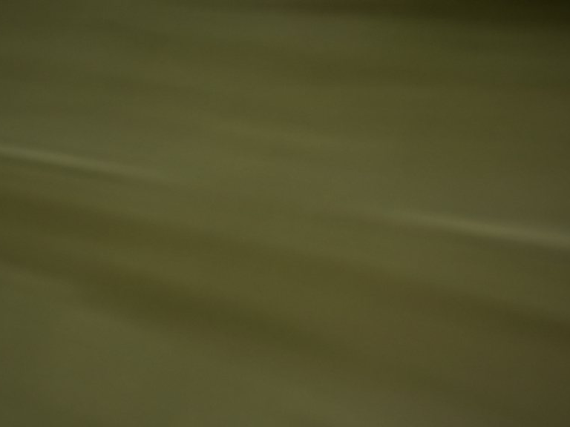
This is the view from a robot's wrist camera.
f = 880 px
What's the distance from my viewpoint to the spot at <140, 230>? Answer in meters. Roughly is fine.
Roughly 0.23 m.
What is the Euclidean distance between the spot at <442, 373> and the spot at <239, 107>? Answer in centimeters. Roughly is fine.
Around 10 cm, point to point.
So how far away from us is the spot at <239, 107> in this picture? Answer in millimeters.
It's roughly 254 mm from the lens.
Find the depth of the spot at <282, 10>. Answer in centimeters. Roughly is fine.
That's 28 cm.
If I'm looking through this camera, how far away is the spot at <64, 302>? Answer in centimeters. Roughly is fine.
It's roughly 22 cm from the lens.
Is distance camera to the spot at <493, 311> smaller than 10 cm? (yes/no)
no
